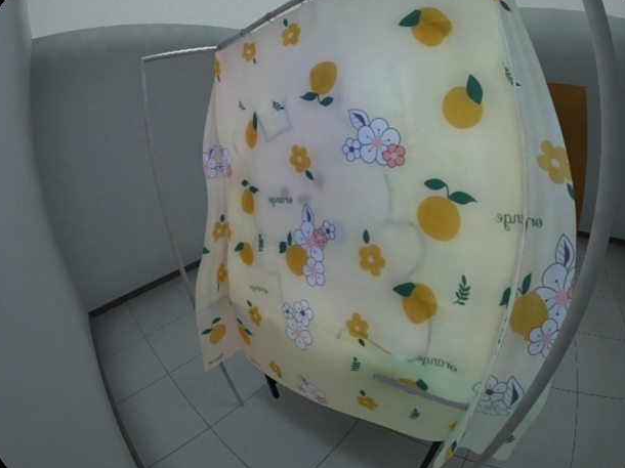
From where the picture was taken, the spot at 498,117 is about 37.2 cm away.
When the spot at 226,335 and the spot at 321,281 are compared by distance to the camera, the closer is the spot at 321,281.
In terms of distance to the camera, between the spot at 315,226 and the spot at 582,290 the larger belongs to the spot at 315,226.
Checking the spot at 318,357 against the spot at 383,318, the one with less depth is the spot at 383,318.
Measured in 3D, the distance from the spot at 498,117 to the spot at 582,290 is 34.4 cm.
